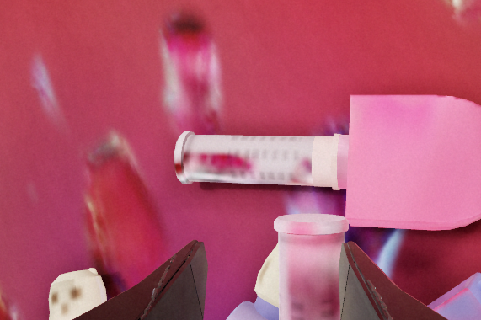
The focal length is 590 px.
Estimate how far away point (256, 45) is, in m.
0.279
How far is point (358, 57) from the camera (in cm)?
26.6
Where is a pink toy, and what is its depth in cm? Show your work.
Location: (436, 180)
Endpoints: (354, 95), (354, 226)
Apparent span = 226 − 95 = 131 px
Real span ≈ 5.2 cm
Depth = focal length × real span / apparent span = 590 × 5.2 / 131 = 23.4 cm
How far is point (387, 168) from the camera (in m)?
0.226
